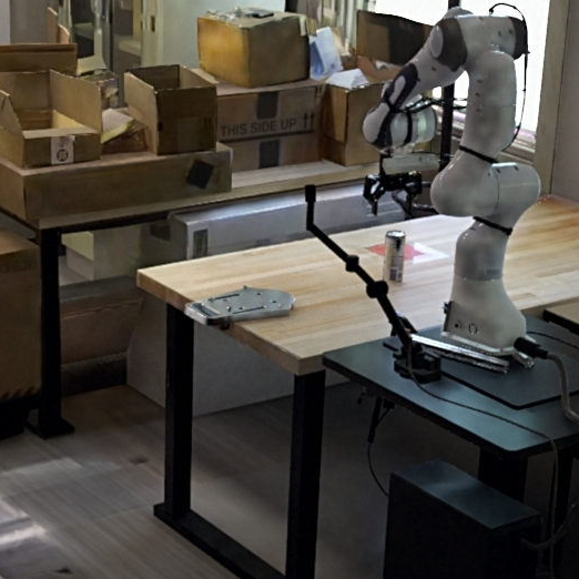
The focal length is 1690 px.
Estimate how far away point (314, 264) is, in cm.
457.2
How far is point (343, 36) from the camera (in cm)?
597.7
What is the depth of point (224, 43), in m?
5.493
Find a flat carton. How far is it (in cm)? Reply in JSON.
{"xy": [118, 172], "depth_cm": 502.7}
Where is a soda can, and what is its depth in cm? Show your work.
Position in the image: (390, 255)
Opposite edges: (392, 284), (396, 229)
Apparent span = sqrt((396 - 392)^2 + (284 - 229)^2) = 55 px
True span: about 14.4 cm
Distance = focal length * true span / apparent span = 1690 * 14.4 / 55 = 442.5 cm
